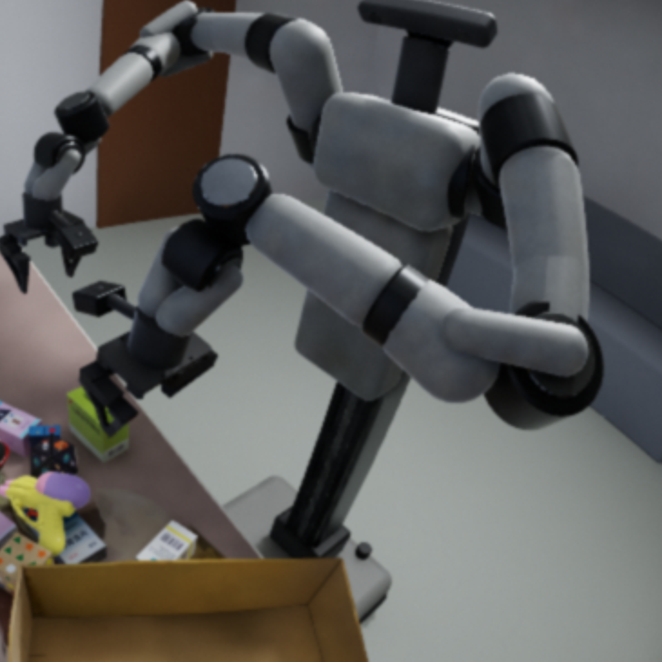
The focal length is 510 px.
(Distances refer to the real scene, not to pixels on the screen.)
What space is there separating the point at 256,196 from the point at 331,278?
0.089 m

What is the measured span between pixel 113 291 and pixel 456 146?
1.322 ft

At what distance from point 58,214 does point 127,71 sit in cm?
24.2

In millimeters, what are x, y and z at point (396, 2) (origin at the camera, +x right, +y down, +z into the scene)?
(107, -400, 551)

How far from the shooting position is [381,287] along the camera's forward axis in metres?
0.372

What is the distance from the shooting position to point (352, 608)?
42.9 centimetres

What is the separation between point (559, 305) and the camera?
0.371 meters

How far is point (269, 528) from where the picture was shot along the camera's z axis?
1.244 metres

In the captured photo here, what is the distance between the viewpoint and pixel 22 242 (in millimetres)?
578

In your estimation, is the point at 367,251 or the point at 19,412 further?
the point at 19,412

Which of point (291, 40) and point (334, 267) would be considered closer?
point (334, 267)

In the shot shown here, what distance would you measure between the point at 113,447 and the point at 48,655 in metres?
0.289

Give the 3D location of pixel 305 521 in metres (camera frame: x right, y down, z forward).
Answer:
(-0.045, 0.428, 1.109)

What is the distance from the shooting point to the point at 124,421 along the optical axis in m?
0.427

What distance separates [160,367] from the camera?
17.65 inches

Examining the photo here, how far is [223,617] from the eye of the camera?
18.65 inches

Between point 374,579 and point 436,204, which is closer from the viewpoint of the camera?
point 436,204

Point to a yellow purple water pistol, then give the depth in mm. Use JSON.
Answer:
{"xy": [40, 497], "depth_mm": 474}
